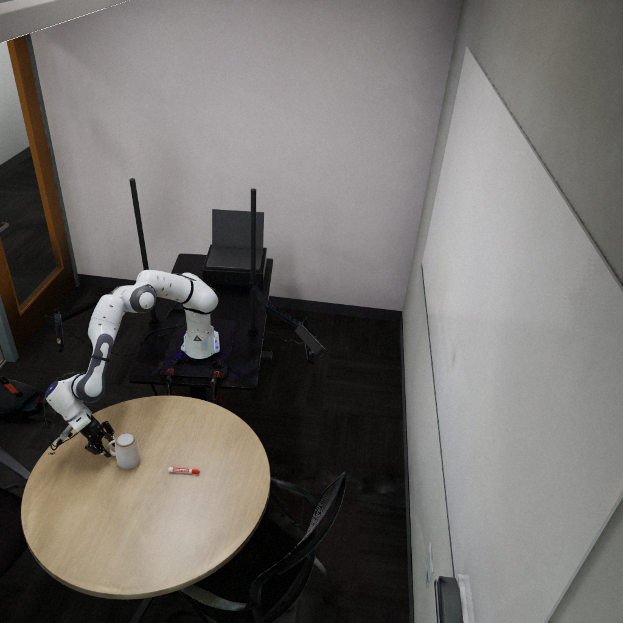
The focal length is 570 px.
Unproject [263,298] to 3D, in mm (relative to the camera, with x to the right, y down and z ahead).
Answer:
(-228, -62, 2698)

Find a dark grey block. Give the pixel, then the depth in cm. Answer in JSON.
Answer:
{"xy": [446, 601], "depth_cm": 163.5}

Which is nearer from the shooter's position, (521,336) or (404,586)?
(521,336)

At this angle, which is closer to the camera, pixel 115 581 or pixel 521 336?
pixel 521 336

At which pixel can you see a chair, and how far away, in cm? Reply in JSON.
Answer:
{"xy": [233, 600], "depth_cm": 211.6}

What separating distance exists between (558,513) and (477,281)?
1.010m

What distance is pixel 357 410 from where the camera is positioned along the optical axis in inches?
142.43

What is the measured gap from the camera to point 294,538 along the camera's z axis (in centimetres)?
234.2

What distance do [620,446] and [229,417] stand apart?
72.19 inches

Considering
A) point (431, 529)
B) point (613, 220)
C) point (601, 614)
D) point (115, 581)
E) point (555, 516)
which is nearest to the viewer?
point (601, 614)

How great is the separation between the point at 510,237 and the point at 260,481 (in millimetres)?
1311

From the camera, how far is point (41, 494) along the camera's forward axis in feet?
6.964

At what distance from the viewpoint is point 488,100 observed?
2141mm

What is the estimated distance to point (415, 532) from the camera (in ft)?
8.857

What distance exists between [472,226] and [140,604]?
2.157m

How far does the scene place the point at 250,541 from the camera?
231.5 centimetres

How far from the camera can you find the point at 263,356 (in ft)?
12.704

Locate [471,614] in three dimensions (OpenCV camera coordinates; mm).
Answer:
(444, 840, 1584)

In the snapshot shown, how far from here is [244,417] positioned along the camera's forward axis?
3502mm

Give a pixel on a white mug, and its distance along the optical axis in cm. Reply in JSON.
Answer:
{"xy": [124, 449], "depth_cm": 218.2}
